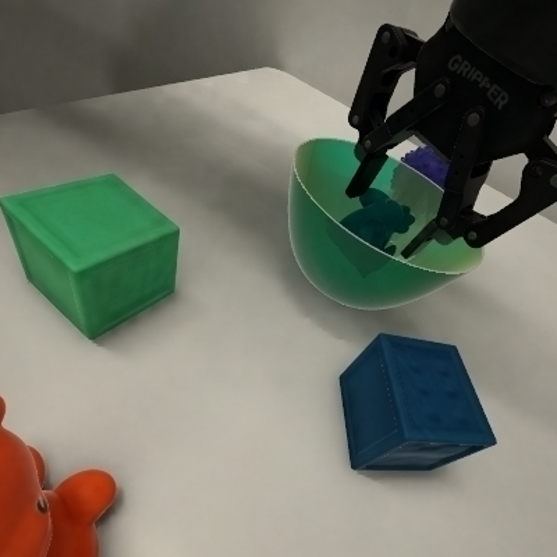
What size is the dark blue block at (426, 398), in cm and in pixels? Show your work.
Real span ≈ 7.3 cm
Edges: (343, 409), (476, 392)
Span in the image = √((476 - 343)² + (409 - 392)²) = 134 px
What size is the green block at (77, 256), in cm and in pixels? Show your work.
Real span ≈ 8.4 cm
Edges: (26, 275), (172, 222)
Span in the image = √((172 - 26)² + (275 - 222)²) = 155 px
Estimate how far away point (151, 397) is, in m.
0.157
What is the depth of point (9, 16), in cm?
79.3
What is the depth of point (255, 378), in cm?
18.4
